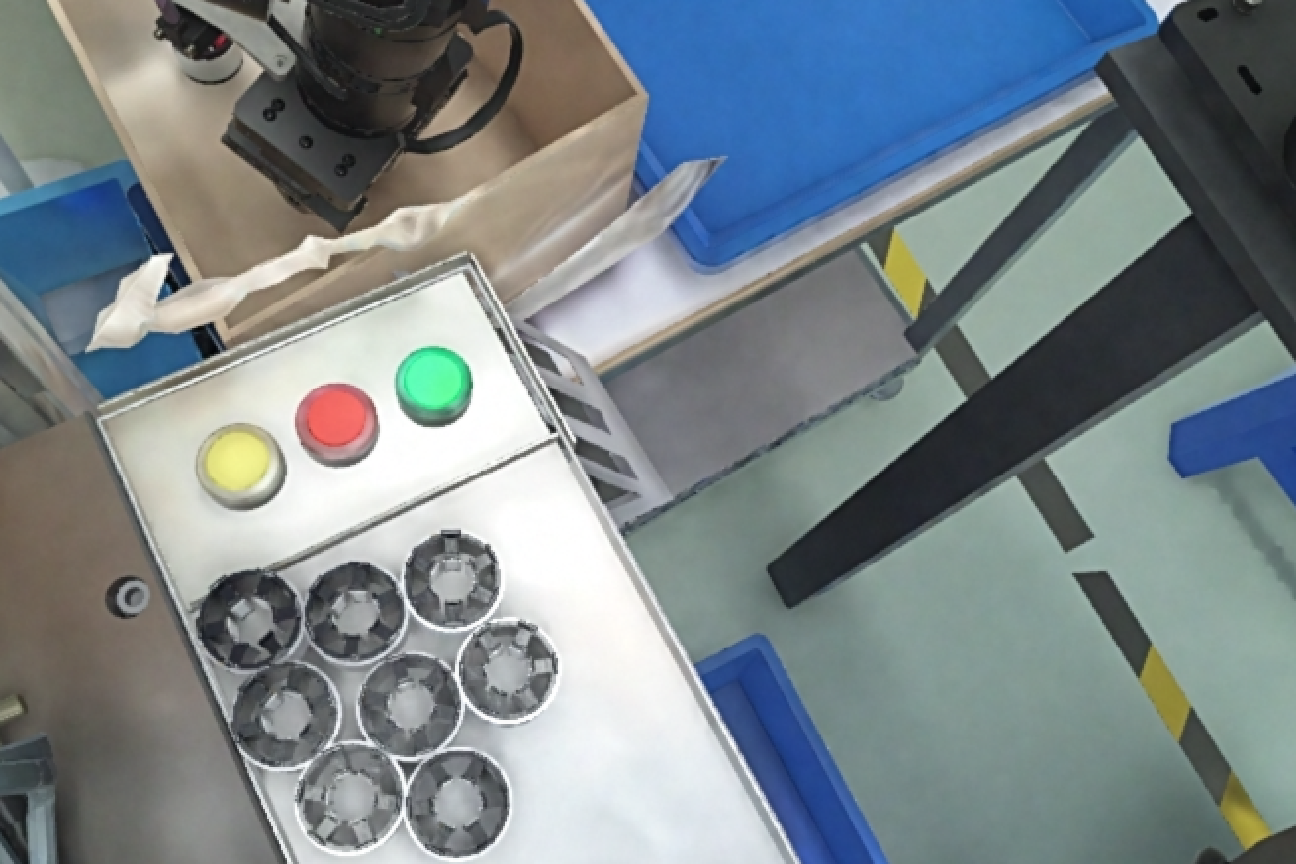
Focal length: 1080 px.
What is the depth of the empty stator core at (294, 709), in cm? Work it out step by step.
Physical size ≈ 3.5 cm
Opposite edges: (241, 751), (331, 680)
Size in the image = √((331 − 241)² + (751 − 680)²) = 115 px
Distance from the camera = focal length × physical size ÷ size in the image = 1080 × 3.5 ÷ 115 = 32.9 cm
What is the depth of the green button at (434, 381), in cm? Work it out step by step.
Physical size ≈ 2.2 cm
Opposite edges: (403, 381), (462, 381)
Size in the image = 462 − 403 = 59 px
Distance from the camera = focal length × physical size ÷ size in the image = 1080 × 2.2 ÷ 59 = 40.3 cm
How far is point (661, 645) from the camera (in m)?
0.40
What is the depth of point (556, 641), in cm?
39.3
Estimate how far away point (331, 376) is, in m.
0.41
